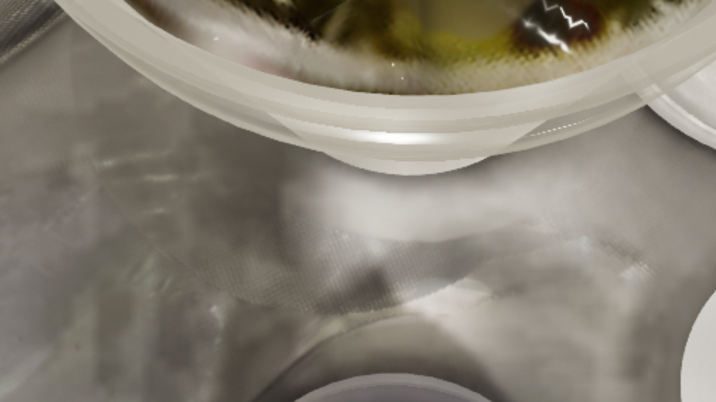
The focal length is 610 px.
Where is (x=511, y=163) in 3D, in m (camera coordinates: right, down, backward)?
(0.070, -0.016, -0.271)

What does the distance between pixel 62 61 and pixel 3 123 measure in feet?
0.126

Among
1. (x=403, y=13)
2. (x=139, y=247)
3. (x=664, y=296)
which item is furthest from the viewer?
(x=139, y=247)

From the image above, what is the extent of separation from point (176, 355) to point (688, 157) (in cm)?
24.4

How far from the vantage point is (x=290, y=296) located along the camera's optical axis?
0.271 metres

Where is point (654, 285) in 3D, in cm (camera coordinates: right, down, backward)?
(13.2, 3.7, -25.9)

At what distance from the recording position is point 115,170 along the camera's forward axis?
284mm

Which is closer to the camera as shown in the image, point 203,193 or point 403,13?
point 403,13

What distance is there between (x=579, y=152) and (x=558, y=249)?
0.045 metres

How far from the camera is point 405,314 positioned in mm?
266

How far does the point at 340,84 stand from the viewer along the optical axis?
0.411 feet

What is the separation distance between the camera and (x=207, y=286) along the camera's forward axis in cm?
27.5

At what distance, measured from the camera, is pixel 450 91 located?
12.6 centimetres

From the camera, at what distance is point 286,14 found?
0.430 ft

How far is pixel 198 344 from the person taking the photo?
0.271 meters

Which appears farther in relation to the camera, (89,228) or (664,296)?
(89,228)

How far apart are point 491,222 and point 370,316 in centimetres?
6.8

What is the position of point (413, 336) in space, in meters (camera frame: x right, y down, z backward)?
(0.026, 0.060, -0.265)

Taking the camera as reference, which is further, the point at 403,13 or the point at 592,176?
the point at 592,176

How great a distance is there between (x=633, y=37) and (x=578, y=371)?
0.176 metres

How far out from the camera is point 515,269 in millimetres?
265

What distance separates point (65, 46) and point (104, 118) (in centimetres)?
3.7

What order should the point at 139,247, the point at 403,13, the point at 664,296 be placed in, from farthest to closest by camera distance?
1. the point at 139,247
2. the point at 664,296
3. the point at 403,13
